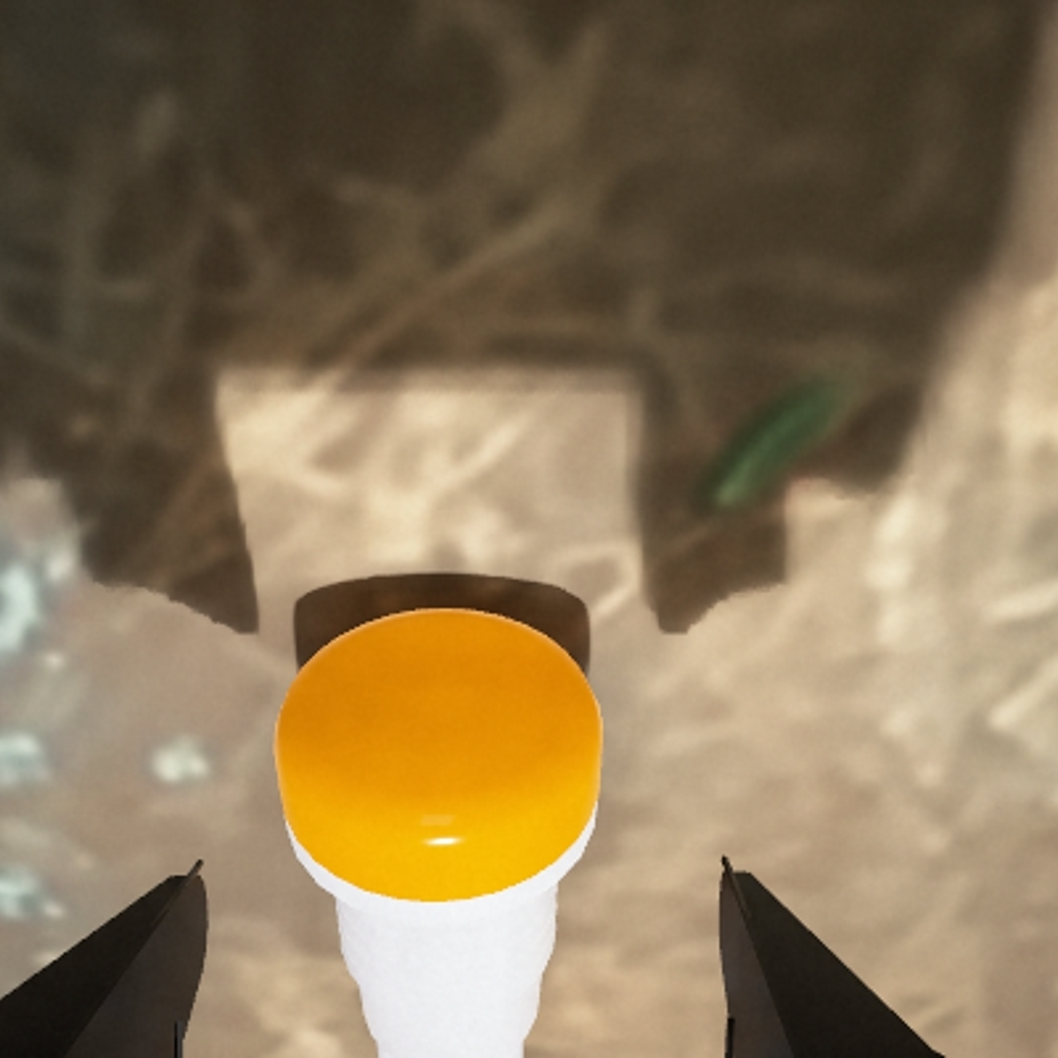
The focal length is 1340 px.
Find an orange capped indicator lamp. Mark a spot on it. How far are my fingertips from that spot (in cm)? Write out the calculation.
Where the fingertips would meet: pixel (456, 885), depth ≈ 9.5 cm
Orange capped indicator lamp: pixel (398, 789), depth ≈ 10.1 cm
Ahead = object depth − fingertip depth = 10.1 − 9.5 = 0.6 cm
Right of the fingertips ≈ -0.5 cm
Down from the fingertips ≈ -0.6 cm
Total distance = √(ahead² + right² + down²) = √(0.6² + (-0.5)² + (-0.6)²) = 1.0 cm
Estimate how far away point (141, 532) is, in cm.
11.8
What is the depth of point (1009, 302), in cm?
10.7
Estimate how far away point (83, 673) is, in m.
0.126
